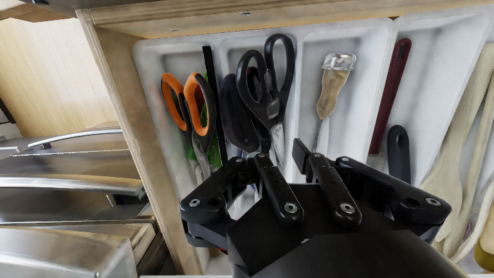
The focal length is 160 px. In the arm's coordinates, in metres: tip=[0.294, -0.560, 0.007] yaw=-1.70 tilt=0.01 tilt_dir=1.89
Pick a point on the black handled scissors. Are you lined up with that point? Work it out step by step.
Black handled scissors: pixel (260, 111)
Spot straight below the gripper: (273, 129)
Offset right in the image ≈ -0.019 m
Offset up in the image ≈ 0.030 m
Image right, in the arm's axes = (cos(yaw), sin(yaw)) = (cos(-1.70), sin(-1.70)) = (-0.129, -0.992)
Image up, in the arm's axes = (-sin(yaw), cos(yaw)) = (0.992, -0.129)
Move = offset right × image right + offset up × image up = -0.019 × (-0.129, -0.992) + 0.030 × (0.992, -0.129) = (0.032, 0.015) m
Target = tip + move = (0.294, -0.560) + (0.032, 0.015) = (0.326, -0.545) m
Distance to move = √(0.032² + 0.015²) = 0.035 m
Lined up (within 0.02 m)? 0.035 ≥ 0.02, so no
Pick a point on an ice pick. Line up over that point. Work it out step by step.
Ice pick: pixel (333, 82)
Spot straight below the gripper: (273, 129)
Offset right in the image ≈ 0.074 m
Offset up in the image ≈ 0.062 m
Image right, in the arm's axes = (cos(yaw), sin(yaw)) = (cos(-1.70), sin(-1.70)) = (-0.129, -0.992)
Image up, in the arm's axes = (-sin(yaw), cos(yaw)) = (0.992, -0.129)
Move = offset right × image right + offset up × image up = 0.074 × (-0.129, -0.992) + 0.062 × (0.992, -0.129) = (0.052, -0.081) m
Target = tip + move = (0.294, -0.560) + (0.052, -0.081) = (0.346, -0.641) m
Distance to move = √(0.052² + (-0.081)²) = 0.096 m
Lined up before the move (within 0.02 m)? 0.096 ≥ 0.02, so no
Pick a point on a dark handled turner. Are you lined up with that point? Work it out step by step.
Dark handled turner: pixel (396, 148)
Spot straight below the gripper: (273, 129)
Offset right in the image ≈ 0.182 m
Offset up in the image ≈ -0.031 m
Image right, in the arm's axes = (cos(yaw), sin(yaw)) = (cos(-1.70), sin(-1.70)) = (-0.129, -0.992)
Image up, in the arm's axes = (-sin(yaw), cos(yaw)) = (0.992, -0.129)
Move = offset right × image right + offset up × image up = 0.182 × (-0.129, -0.992) + (-0.031) × (0.992, -0.129) = (-0.054, -0.177) m
Target = tip + move = (0.294, -0.560) + (-0.054, -0.177) = (0.240, -0.737) m
Distance to move = √((-0.054)² + (-0.177)²) = 0.185 m
Lined up (within 0.02 m)? 0.185 ≥ 0.02, so no
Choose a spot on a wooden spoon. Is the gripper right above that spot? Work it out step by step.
Wooden spoon: pixel (480, 143)
Spot straight below the gripper: (273, 129)
Offset right in the image ≈ 0.285 m
Offset up in the image ≈ -0.018 m
Image right, in the arm's axes = (cos(yaw), sin(yaw)) = (cos(-1.70), sin(-1.70)) = (-0.129, -0.992)
Image up, in the arm's axes = (-sin(yaw), cos(yaw)) = (0.992, -0.129)
Move = offset right × image right + offset up × image up = 0.285 × (-0.129, -0.992) + (-0.018) × (0.992, -0.129) = (-0.055, -0.280) m
Target = tip + move = (0.294, -0.560) + (-0.055, -0.280) = (0.239, -0.840) m
Distance to move = √((-0.055)² + (-0.280)²) = 0.285 m
Lined up (within 0.02 m)? 0.285 ≥ 0.02, so no
